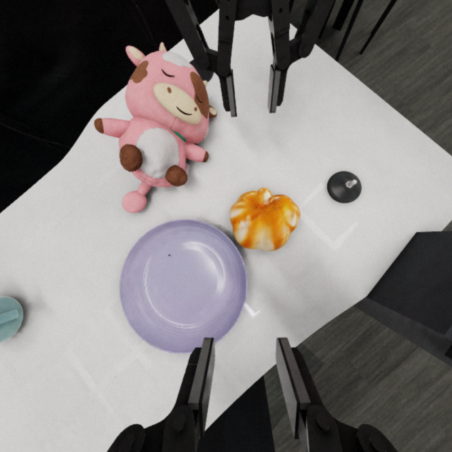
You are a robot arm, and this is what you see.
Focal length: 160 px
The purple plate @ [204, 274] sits 172 millimeters from the gripper's fingertips.
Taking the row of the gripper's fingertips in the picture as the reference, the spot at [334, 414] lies below it.
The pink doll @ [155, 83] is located 300 millimeters from the end effector's fingertips.
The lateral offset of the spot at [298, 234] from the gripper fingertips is 99 millimeters right.
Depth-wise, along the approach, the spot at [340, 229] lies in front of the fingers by 177 millimeters.
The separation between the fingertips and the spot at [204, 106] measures 311 millimeters.
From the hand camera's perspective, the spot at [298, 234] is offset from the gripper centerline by 37 millimeters up.
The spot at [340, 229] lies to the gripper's right.
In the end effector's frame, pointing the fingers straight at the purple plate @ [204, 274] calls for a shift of 60 millimeters left and 27 millimeters down.
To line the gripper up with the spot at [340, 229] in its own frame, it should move 170 millimeters right and 47 millimeters up.
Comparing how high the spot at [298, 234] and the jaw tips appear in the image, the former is higher.
